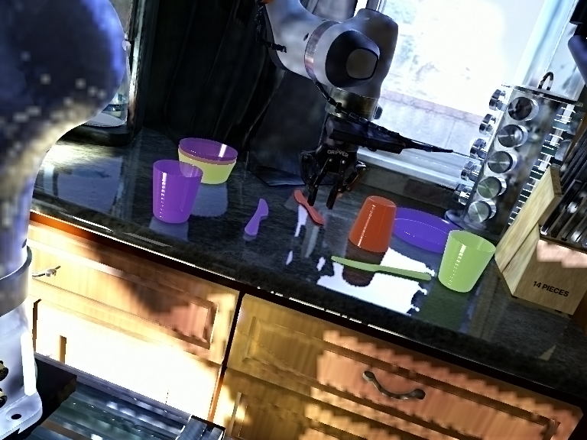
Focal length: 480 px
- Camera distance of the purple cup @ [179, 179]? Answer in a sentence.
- The distance between the lens and the purple cup @ [179, 179] is 0.717 meters.
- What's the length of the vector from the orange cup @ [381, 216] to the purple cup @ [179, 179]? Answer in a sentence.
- Between the orange cup @ [381, 216] and the purple cup @ [179, 179], the distance is 0.352 meters.
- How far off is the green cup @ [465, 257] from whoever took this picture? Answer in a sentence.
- From the viewpoint of this photo, the green cup @ [465, 257] is 0.756 meters away.
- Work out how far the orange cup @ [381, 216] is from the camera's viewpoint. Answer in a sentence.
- The camera sees the orange cup @ [381, 216] at a depth of 0.840 meters.
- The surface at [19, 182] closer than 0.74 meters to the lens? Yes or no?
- Yes.
